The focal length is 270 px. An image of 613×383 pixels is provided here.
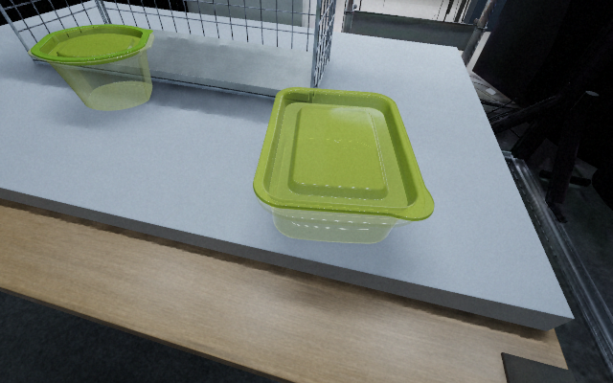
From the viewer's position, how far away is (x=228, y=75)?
0.341 m

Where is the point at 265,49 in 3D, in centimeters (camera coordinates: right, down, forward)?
(-6.3, -22.0, 41.7)

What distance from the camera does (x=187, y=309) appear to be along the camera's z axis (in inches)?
7.14

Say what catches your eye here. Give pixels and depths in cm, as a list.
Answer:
- round clear container [121, 81]: 28.2 cm
- rectangular clear container [296, 223]: 18.1 cm

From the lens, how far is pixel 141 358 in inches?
26.91

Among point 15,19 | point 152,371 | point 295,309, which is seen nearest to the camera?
point 295,309

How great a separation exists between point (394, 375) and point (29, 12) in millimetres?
1618

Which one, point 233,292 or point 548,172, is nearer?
point 233,292

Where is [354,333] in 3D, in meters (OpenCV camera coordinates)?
(0.032, 0.093, 0.176)

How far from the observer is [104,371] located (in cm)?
66.0

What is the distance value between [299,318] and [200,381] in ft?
2.160

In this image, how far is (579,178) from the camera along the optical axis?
3.933 ft

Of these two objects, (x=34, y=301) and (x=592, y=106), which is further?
(x=592, y=106)

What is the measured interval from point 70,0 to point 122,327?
62.48 inches

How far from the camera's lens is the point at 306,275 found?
0.664 ft

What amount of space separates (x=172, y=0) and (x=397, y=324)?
5.174 ft

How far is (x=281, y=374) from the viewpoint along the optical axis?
0.159 m

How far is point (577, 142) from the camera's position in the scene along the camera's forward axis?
3.306 feet
